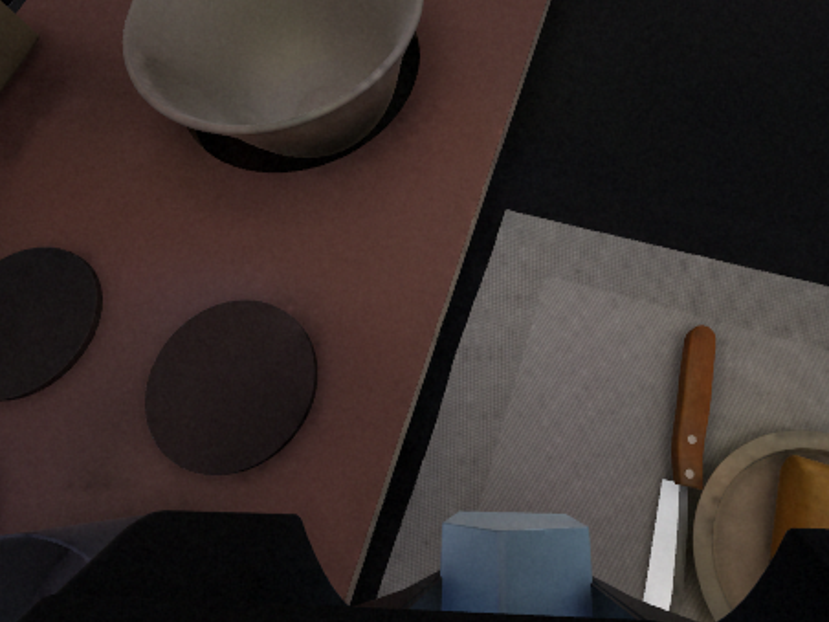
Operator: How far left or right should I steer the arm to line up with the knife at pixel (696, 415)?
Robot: right 4.2 in
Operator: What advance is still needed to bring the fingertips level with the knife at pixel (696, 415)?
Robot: approximately 4.4 in
